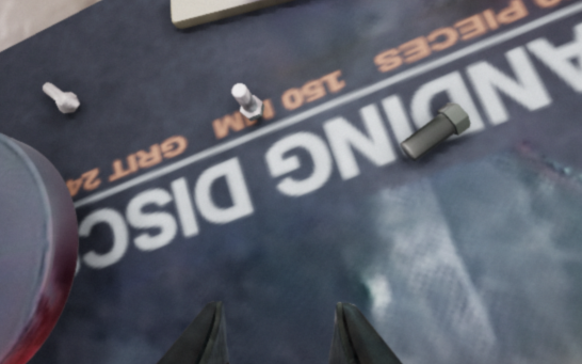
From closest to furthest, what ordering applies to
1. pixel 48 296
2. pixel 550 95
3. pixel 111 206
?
pixel 48 296 < pixel 550 95 < pixel 111 206

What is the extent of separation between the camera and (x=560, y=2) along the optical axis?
6.75 inches

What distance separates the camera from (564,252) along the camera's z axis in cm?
15.4

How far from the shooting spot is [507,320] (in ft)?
0.503

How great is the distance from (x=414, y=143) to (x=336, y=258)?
51 millimetres

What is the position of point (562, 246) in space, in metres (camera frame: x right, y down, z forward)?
(0.091, 0.022, 0.155)

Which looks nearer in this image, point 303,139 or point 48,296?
point 48,296

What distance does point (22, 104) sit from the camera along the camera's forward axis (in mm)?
212

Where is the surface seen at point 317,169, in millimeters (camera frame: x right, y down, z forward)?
(10, -5, 177)

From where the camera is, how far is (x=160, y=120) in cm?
19.5

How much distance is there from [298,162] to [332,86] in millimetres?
34

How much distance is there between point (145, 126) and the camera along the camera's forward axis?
0.196 meters

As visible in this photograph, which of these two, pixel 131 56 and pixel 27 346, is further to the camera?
pixel 131 56

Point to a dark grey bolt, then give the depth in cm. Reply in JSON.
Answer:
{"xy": [452, 119], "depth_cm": 16.0}

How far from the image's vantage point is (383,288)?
163mm

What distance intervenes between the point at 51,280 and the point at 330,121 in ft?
0.377

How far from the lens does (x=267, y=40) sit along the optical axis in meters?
0.193

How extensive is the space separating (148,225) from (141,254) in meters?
0.012

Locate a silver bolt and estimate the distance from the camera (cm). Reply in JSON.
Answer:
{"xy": [254, 107], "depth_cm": 17.8}
